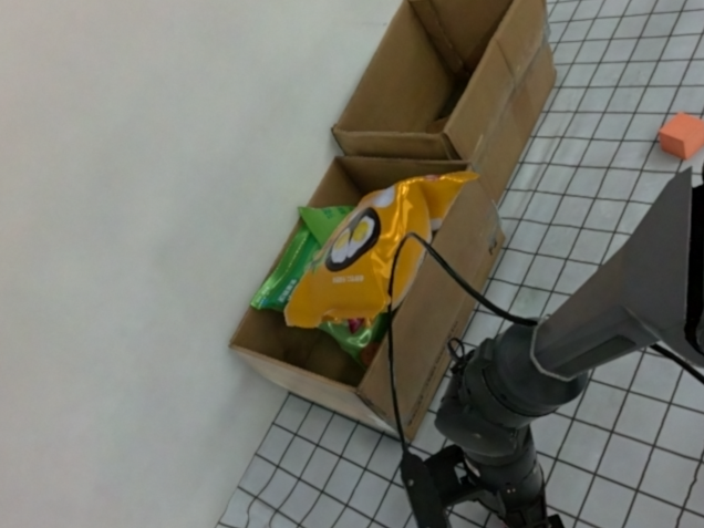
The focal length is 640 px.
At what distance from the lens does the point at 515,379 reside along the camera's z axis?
1.270ft

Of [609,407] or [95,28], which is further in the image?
[609,407]

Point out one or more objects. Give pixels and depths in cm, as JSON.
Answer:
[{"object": "orange cube block", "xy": [687, 141], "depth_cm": 79.2}, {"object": "yellow snack bag", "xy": [365, 273], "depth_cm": 62.7}, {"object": "brown cardboard box", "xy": [478, 57], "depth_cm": 101.9}]

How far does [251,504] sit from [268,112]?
491mm

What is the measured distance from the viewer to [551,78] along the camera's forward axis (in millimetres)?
970

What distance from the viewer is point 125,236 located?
25.57 inches

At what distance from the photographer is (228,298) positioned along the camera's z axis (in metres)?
0.774

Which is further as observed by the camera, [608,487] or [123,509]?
[123,509]

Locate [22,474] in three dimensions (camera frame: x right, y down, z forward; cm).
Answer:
(-32.3, 20.6, 59.5)

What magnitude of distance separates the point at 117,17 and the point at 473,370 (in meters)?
0.470

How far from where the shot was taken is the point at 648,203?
804 millimetres

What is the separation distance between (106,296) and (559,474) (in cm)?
49.9

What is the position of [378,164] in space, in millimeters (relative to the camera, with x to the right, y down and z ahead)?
(32, -130, 851)

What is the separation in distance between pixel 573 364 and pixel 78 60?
0.502 m

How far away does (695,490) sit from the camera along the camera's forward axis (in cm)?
61.0

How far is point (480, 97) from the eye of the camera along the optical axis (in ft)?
2.638

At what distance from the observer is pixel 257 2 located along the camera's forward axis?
744mm

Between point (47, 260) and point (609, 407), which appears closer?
point (47, 260)
